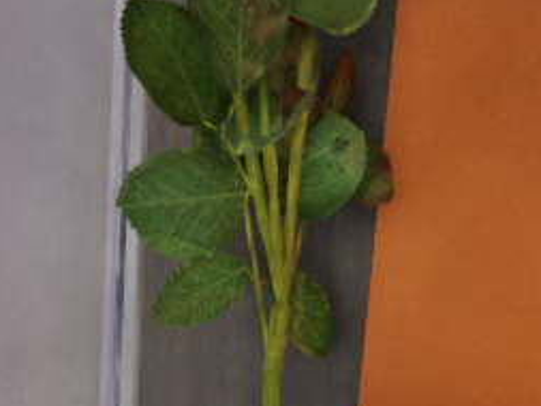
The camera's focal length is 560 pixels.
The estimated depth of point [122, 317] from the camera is 0.322 meters.
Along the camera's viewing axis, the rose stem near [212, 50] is 0.167 meters out.
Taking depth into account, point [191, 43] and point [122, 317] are 0.201 meters apart.
